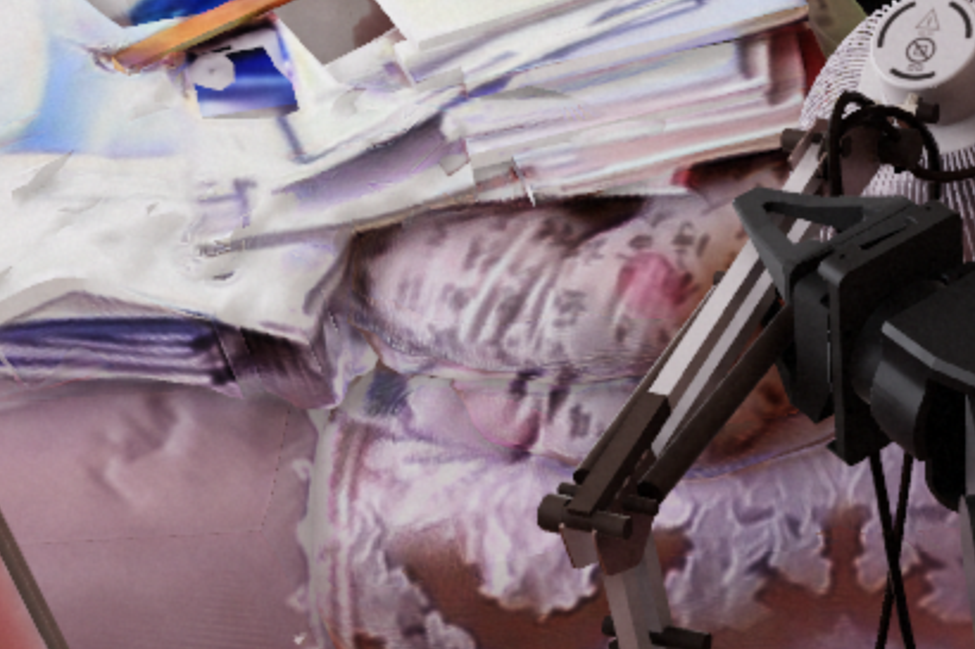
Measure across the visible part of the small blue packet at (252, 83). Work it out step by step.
True span ≈ 5.5 cm
Edge pixels: (197, 95), (287, 77)
Span in pixels = √((287 - 197)² + (95 - 77)²) = 92 px
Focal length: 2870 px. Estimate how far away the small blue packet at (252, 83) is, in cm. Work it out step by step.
Distance from the camera = focal length × true span / span in pixels = 2870 × 5.5 / 92 = 171.6 cm
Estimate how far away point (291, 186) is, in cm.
164.1
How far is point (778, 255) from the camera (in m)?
1.147
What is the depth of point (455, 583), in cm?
168.9
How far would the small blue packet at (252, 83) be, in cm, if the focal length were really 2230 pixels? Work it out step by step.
Distance from the camera = focal length × true span / span in pixels = 2230 × 5.5 / 92 = 133.3 cm
